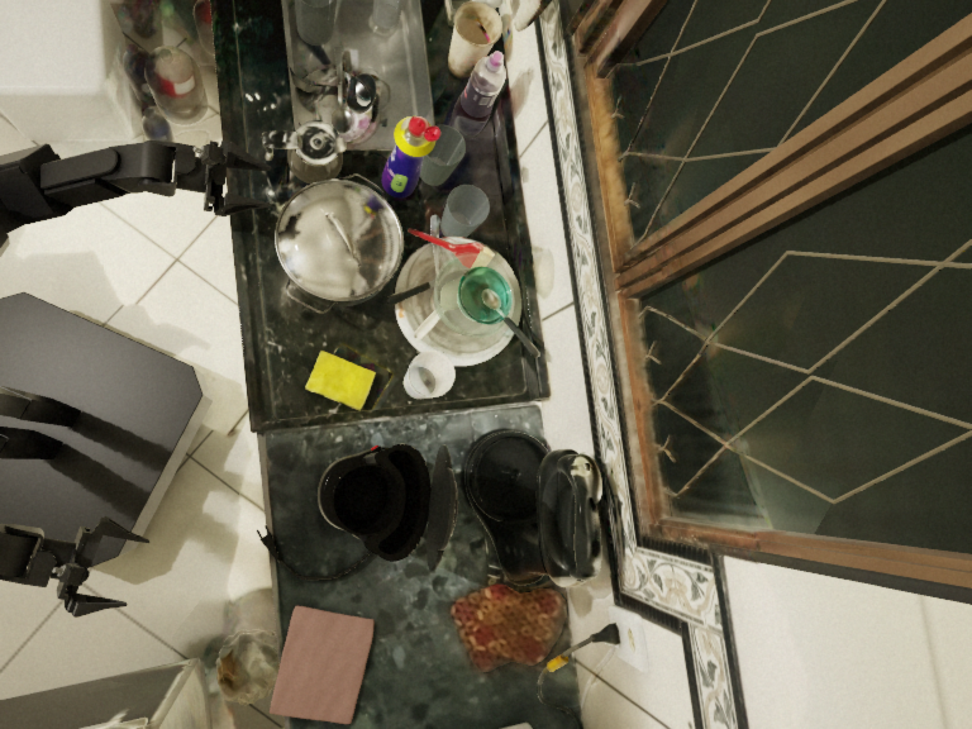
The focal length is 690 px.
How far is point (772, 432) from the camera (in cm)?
81.9
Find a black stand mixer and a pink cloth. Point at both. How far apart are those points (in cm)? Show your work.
Black stand mixer: at (522, 504), depth ≈ 138.5 cm
Pink cloth: at (317, 658), depth ≈ 127.5 cm
Offset across the image ≈ 46.4 cm
Depth offset = 138.5 - 127.5 = 11.0 cm
Straight-line distance = √(offset across the image² + depth offset²) = √(46.4² + 11.0²) = 47.7 cm
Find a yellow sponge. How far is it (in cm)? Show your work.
Pixel: (333, 381)
Edges: (314, 369), (369, 392)
Span in the image = √((369 - 314)² + (392 - 369)²) = 60 px
Actual span ≈ 11.5 cm
Depth = focal length · actual span / span in the image = 690 · 11.5 / 60 = 132.2 cm
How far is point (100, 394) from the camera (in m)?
1.909
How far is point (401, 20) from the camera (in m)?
1.662
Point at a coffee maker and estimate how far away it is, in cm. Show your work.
Pixel: (379, 487)
Edges: (387, 447), (387, 560)
Span in the image = 560 - 447 = 113 px
Actual span ≈ 17.9 cm
Depth = focal length · actual span / span in the image = 690 · 17.9 / 113 = 109.3 cm
